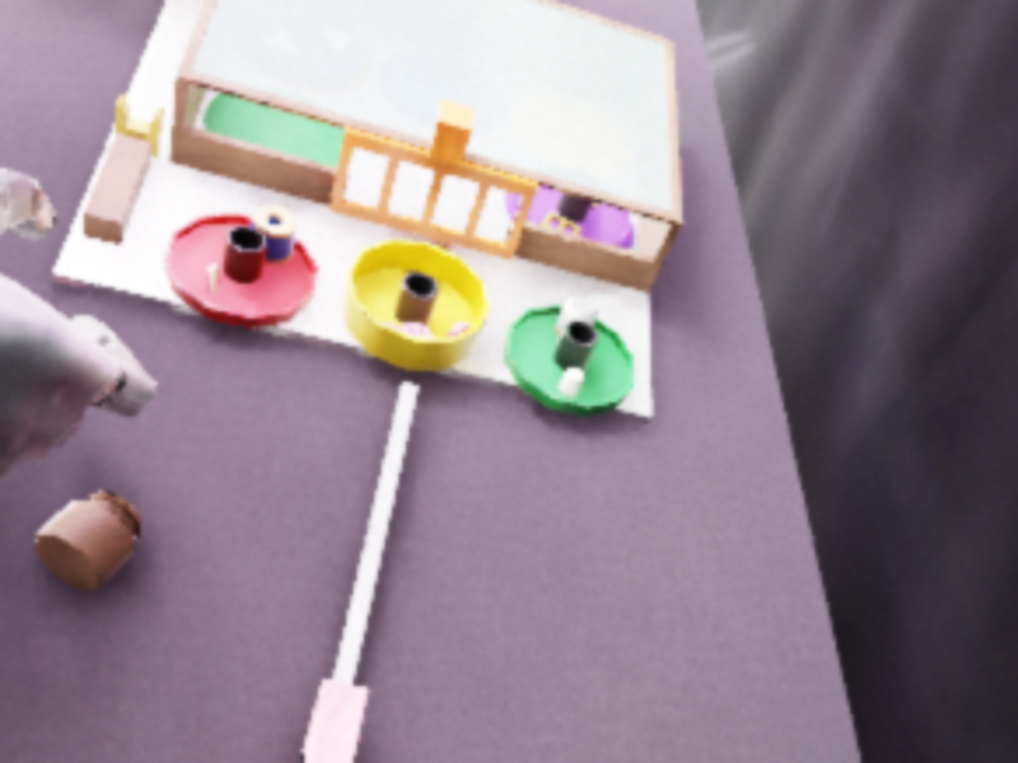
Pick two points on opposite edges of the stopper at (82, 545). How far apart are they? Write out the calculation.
Physical size ~ 4.1 cm
Edge pixels: (55, 574), (128, 500)
Apparent size = sqrt((128 - 55)**2 + (574 - 500)**2) = 104 px
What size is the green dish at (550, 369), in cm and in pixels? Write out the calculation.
Physical size ~ 7.7 cm
Edge pixels: (504, 338), (633, 384)
Apparent size = sqrt((633 - 504)**2 + (384 - 338)**2) = 137 px
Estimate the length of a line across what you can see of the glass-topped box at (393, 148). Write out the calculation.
Physical size ~ 32.0 cm
Edge pixels: (130, 85), (681, 217)
Apparent size = sqrt((681 - 130)**2 + (217 - 85)**2) = 567 px
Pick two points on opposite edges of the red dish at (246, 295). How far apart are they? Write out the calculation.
Physical size ~ 7.4 cm
Edge pixels: (165, 254), (314, 284)
Apparent size = sqrt((314 - 165)**2 + (284 - 254)**2) = 152 px
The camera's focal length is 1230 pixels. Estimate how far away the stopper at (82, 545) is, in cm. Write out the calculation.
Depth = focal length * physical size / apparent size = 1230 * 4.1 / 104 = 48.5 cm
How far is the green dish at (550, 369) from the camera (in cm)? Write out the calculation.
Depth = focal length * physical size / apparent size = 1230 * 7.7 / 137 = 69.1 cm
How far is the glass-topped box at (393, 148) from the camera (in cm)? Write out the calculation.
Depth = focal length * physical size / apparent size = 1230 * 32.0 / 567 = 69.4 cm
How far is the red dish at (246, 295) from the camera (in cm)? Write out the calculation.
Depth = focal length * physical size / apparent size = 1230 * 7.4 / 152 = 59.9 cm
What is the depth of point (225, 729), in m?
0.498
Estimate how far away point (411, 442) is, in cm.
62.0
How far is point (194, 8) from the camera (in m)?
0.750
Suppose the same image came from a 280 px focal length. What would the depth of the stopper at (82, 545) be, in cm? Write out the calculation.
Depth = focal length * physical size / apparent size = 280 * 4.1 / 104 = 11.0 cm
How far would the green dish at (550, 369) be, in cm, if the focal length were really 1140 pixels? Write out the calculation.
Depth = focal length * physical size / apparent size = 1140 * 7.7 / 137 = 64.1 cm
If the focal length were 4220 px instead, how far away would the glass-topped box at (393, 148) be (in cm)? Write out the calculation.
Depth = focal length * physical size / apparent size = 4220 * 32.0 / 567 = 238.2 cm
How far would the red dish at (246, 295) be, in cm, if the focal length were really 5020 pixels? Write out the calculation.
Depth = focal length * physical size / apparent size = 5020 * 7.4 / 152 = 244.4 cm
